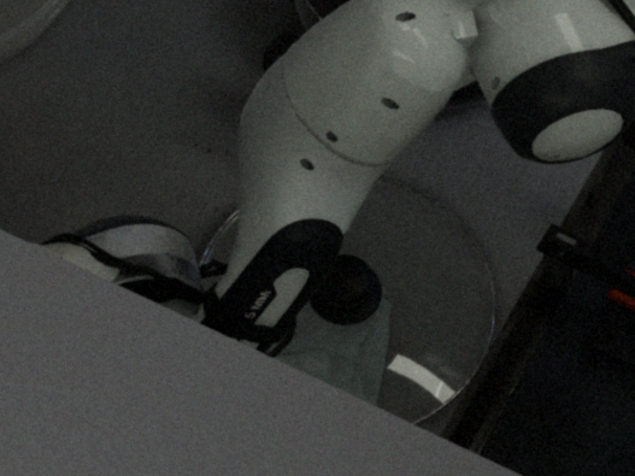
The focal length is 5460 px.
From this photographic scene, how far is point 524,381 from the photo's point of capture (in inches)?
172.73

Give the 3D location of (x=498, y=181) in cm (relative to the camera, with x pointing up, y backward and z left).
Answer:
(4.7, -451.9, -14.9)

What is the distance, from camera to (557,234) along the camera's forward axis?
4.39 m

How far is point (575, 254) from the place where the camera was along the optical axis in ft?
14.40

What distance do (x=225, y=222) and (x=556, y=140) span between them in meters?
0.71

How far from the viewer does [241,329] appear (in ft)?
12.85

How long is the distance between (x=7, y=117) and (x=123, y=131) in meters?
0.10

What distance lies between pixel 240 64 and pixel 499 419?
413 millimetres

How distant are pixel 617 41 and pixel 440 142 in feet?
2.37

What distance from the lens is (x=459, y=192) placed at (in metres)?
4.52

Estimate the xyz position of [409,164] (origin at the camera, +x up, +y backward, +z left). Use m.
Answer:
(0.061, -4.529, -0.076)

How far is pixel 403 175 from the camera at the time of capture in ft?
14.84

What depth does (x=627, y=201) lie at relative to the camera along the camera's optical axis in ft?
14.63

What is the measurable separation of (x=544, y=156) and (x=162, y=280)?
33.1cm

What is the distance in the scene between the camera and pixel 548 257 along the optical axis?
4.51 metres

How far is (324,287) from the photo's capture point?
173.51 inches

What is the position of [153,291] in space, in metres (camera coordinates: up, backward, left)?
(-0.039, -3.998, 0.120)
